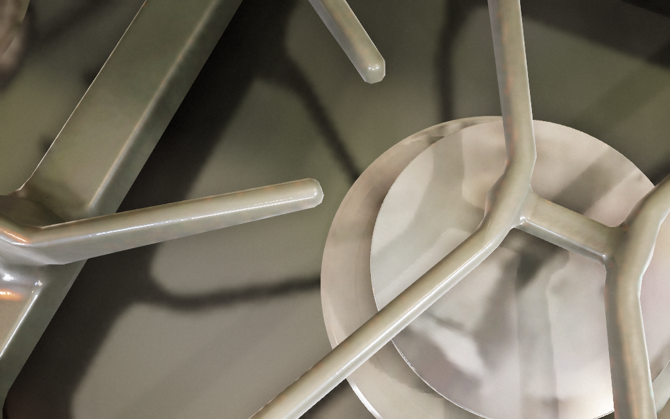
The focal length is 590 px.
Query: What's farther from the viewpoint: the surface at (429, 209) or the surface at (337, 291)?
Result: The surface at (337, 291) lies farther out.
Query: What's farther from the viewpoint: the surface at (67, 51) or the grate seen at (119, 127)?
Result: The surface at (67, 51) lies farther out.
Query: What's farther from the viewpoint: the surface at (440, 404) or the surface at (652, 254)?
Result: The surface at (440, 404) lies farther out.
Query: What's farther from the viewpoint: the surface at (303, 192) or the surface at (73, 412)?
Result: The surface at (73, 412) lies farther out.
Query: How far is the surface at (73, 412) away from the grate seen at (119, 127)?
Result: I'd say 3.1 in.
